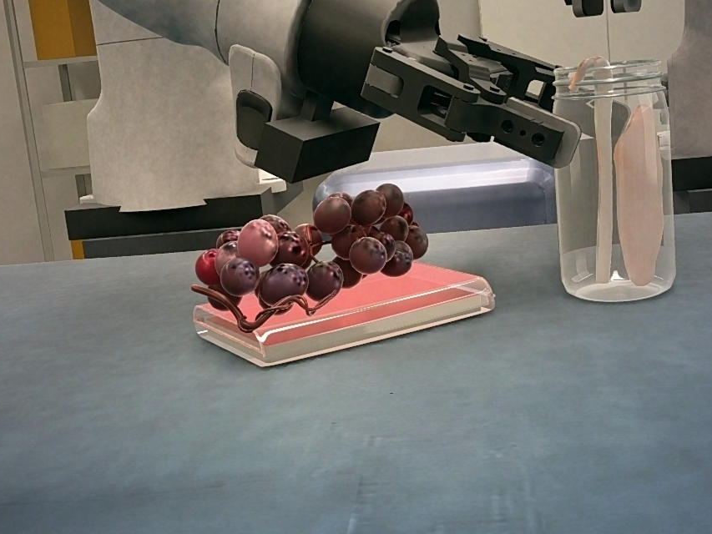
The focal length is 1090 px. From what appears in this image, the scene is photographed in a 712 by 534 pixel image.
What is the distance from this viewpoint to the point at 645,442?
35.3cm

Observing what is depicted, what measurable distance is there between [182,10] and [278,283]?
19.7 centimetres

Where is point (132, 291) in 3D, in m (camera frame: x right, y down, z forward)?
(-0.140, 0.015, 0.681)

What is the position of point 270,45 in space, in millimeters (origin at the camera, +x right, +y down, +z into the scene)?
(-45, -117, 572)

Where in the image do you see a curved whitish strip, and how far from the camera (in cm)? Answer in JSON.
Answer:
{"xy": [581, 73], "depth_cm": 51.0}

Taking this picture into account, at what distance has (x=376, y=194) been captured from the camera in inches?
20.77

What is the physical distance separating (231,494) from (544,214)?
61.1cm

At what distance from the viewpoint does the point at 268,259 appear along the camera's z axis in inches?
19.25

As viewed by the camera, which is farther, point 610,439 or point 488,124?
point 488,124

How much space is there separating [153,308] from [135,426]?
0.691ft

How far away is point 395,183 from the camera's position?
0.926m

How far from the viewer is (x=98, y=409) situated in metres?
0.450

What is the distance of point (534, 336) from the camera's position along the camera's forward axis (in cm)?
48.9

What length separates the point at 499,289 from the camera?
587 mm

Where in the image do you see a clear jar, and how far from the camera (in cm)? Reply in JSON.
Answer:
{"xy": [628, 114], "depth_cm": 50.8}

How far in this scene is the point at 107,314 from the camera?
0.625 meters

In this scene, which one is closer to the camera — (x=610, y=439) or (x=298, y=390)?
(x=610, y=439)

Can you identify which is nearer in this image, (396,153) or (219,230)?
(219,230)

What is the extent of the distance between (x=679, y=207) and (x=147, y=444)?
623 mm

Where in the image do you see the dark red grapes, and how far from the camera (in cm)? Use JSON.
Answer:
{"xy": [289, 277], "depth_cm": 48.6}
